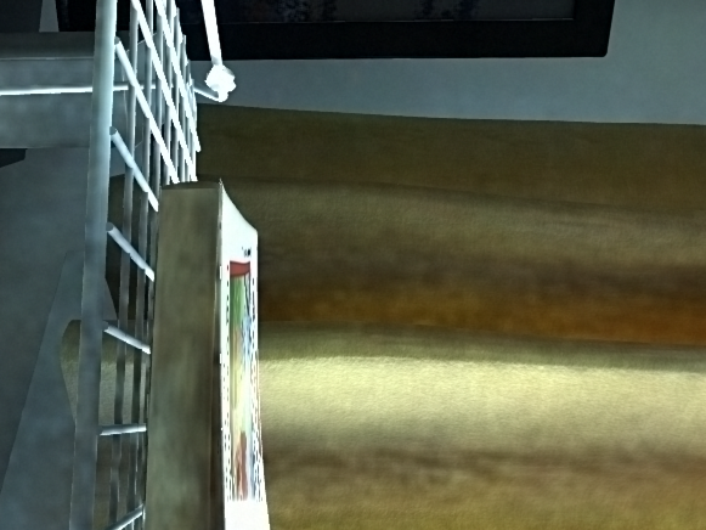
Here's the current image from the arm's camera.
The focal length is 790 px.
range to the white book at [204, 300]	12.5 centimetres
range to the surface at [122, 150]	22.4 centimetres
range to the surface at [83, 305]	20.1 centimetres
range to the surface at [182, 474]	12.4 centimetres
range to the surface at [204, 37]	89.1 centimetres
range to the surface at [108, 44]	21.4 centimetres
